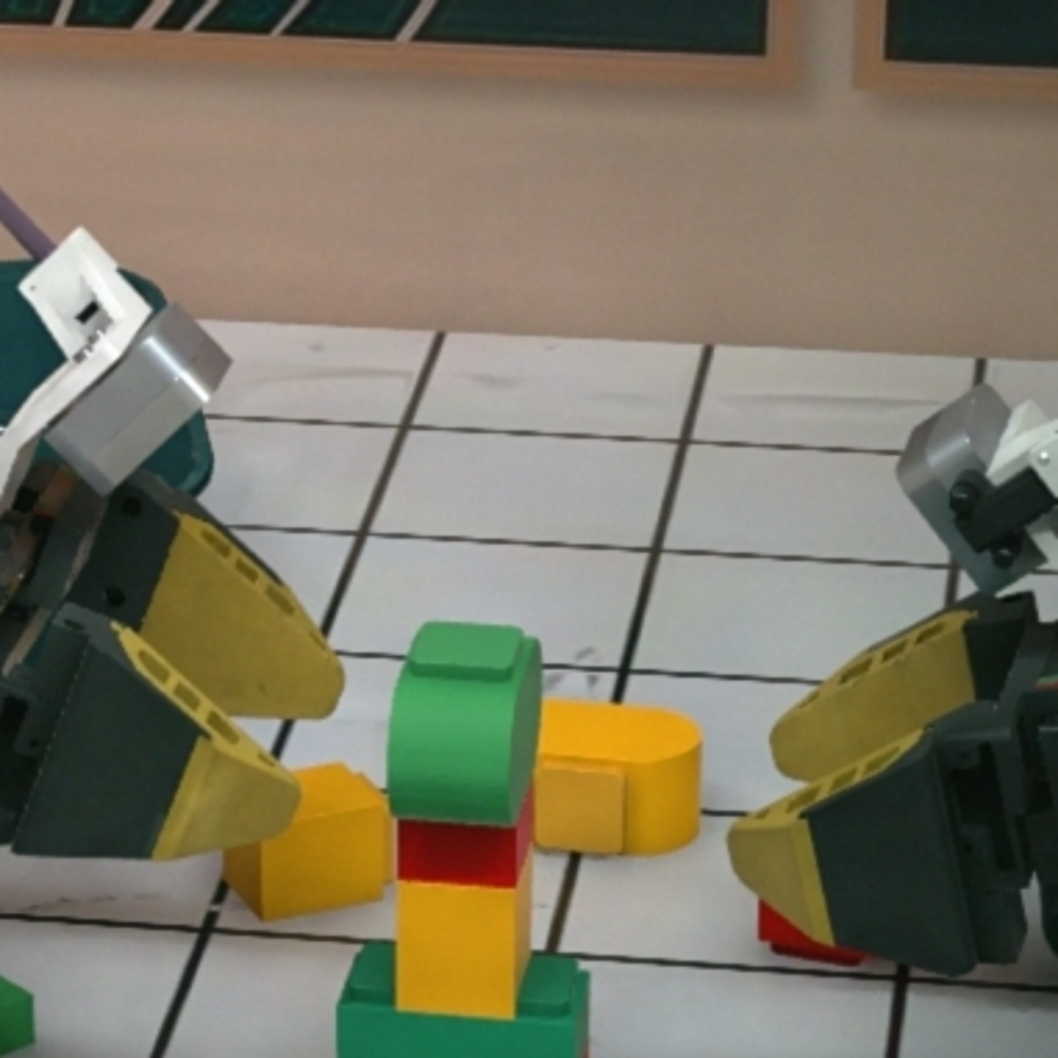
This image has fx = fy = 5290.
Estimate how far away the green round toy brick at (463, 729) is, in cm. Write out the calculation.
Real span ≈ 5.5 cm
Endpoints: (457, 821), (472, 622)
Apparent span = √((472 − 457)² + (821 − 622)²) = 200 px
Depth = focal length × real span ÷ apparent span = 5290 × 5.5 ÷ 200 = 145.5 cm
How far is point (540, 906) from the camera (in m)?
1.538
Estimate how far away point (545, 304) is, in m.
1.968
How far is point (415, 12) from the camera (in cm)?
193.1
